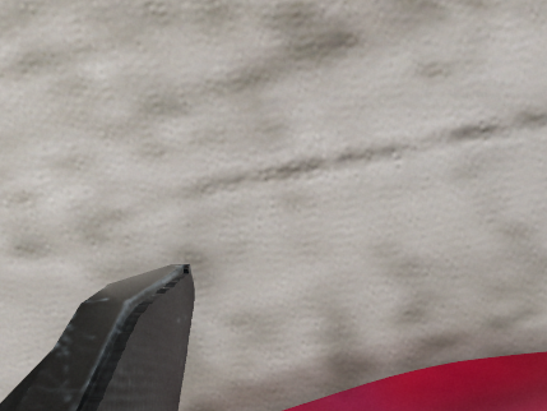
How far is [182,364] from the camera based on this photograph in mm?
97

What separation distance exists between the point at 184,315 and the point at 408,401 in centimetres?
4.1

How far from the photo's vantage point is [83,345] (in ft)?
0.23

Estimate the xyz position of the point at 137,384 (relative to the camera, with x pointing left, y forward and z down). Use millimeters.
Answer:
(17, 74, 22)

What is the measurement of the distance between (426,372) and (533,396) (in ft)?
0.06

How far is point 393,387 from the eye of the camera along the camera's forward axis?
10.3cm

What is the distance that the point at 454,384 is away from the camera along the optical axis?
10.1 cm

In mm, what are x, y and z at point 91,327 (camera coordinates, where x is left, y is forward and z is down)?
(22, 73, 15)

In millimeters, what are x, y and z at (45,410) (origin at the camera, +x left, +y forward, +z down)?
(23, 61, 21)

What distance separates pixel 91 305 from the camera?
77 millimetres

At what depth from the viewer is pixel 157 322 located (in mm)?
83

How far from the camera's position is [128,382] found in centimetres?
7.1

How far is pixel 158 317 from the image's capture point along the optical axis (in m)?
0.08

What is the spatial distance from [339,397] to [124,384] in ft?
0.15

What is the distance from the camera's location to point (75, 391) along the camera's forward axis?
0.06 meters

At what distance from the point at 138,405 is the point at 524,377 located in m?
0.07
